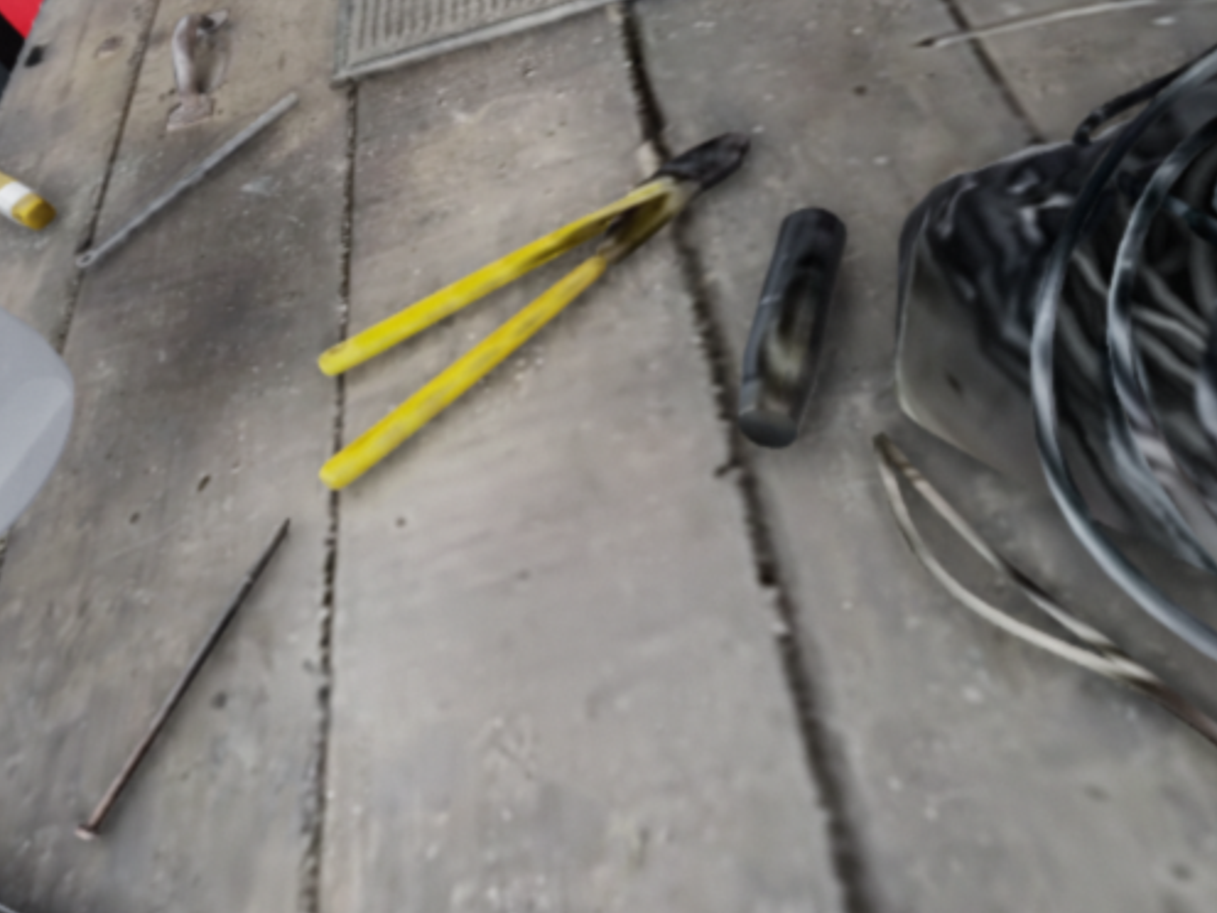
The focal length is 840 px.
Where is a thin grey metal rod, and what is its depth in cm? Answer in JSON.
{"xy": [84, 263], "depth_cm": 39.2}
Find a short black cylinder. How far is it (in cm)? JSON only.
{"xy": [803, 244], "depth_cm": 27.4}
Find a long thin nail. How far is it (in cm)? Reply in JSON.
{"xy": [271, 543], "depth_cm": 28.7}
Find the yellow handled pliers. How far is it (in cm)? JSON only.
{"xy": [617, 246], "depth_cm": 31.9}
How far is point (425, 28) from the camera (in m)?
0.433
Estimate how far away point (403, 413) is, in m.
0.296
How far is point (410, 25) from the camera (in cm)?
43.7
